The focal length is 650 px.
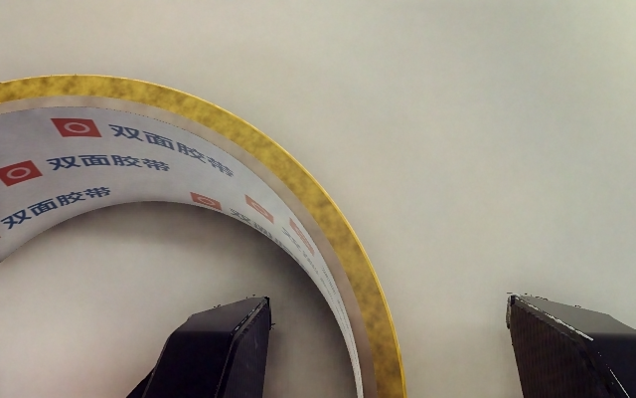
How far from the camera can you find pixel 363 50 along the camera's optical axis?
0.435ft

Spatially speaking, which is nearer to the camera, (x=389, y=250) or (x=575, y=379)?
(x=575, y=379)

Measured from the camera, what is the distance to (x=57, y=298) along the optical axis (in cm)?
11.9

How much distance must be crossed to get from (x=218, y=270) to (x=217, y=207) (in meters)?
0.011

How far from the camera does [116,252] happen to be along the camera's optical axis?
0.122 m

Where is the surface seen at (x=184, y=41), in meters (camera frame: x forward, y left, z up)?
(0.135, 0.028, 0.033)

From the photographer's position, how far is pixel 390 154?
125 mm

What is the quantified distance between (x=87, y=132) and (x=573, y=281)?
8.5 centimetres

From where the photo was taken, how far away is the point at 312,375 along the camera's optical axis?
0.113 metres

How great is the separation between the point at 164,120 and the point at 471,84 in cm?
6.8

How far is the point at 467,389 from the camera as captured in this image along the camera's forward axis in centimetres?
11.1

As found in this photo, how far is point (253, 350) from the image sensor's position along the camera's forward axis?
0.086 m

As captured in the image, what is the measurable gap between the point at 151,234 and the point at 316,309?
1.34 inches

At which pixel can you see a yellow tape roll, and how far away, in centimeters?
(105, 120), 9.0 centimeters

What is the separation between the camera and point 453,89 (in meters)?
0.129

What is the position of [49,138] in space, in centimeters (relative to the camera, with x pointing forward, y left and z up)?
(9.5, 3.9, 0.9)

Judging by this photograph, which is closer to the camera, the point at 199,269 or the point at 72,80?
the point at 72,80
